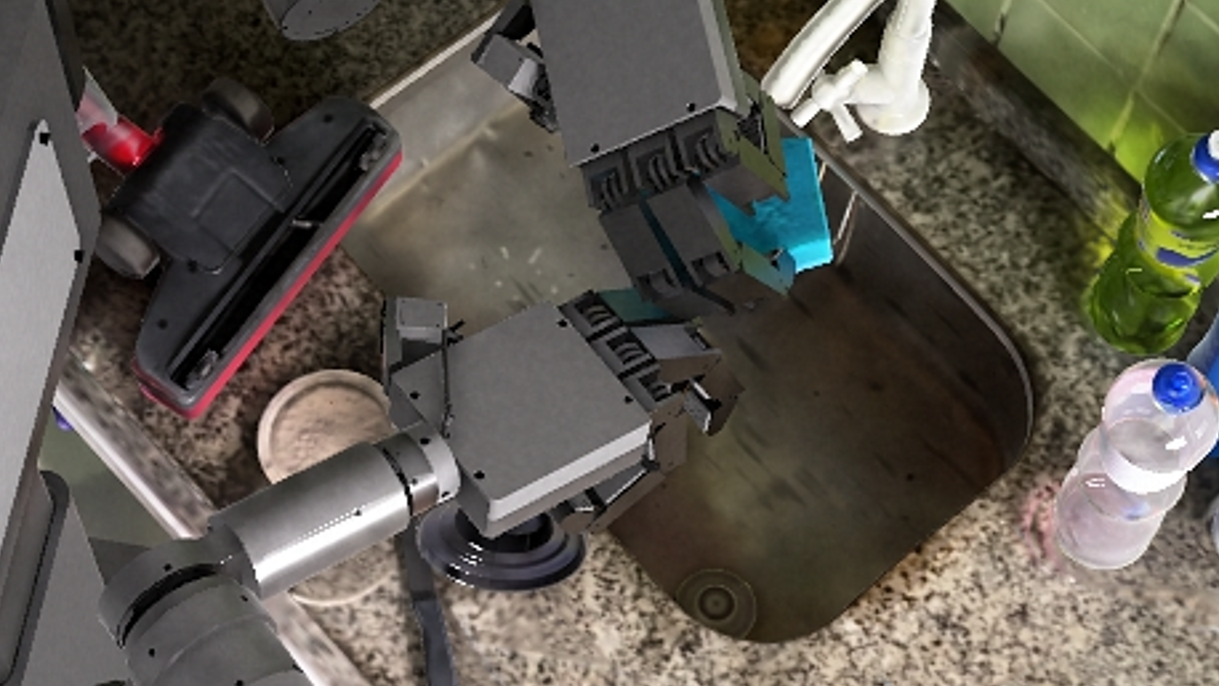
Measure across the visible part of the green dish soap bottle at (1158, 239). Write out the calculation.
True size ≈ 6.3 cm
Opposite edges: (1123, 221), (1218, 269)
Size in pixels = √((1218 − 1123)² + (269 − 221)²) = 106 px
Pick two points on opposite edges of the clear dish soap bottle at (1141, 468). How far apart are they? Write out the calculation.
True size ≈ 6.3 cm
Opposite edges: (1085, 438), (1182, 491)
Size in pixels = √((1182 − 1085)² + (491 − 438)²) = 111 px
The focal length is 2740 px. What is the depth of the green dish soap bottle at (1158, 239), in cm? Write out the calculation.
Distance = focal length × true size / size in pixels = 2740 × 6.3 / 106 = 162.8 cm
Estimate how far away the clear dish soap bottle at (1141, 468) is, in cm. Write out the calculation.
Distance = focal length × true size / size in pixels = 2740 × 6.3 / 111 = 155.5 cm
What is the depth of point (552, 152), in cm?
192.3
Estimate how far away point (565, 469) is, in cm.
139.1
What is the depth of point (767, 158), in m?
1.44
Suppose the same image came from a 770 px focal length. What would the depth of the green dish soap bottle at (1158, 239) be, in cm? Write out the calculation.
Distance = focal length × true size / size in pixels = 770 × 6.3 / 106 = 45.8 cm
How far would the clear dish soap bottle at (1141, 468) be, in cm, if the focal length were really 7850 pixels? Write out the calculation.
Distance = focal length × true size / size in pixels = 7850 × 6.3 / 111 = 445.5 cm
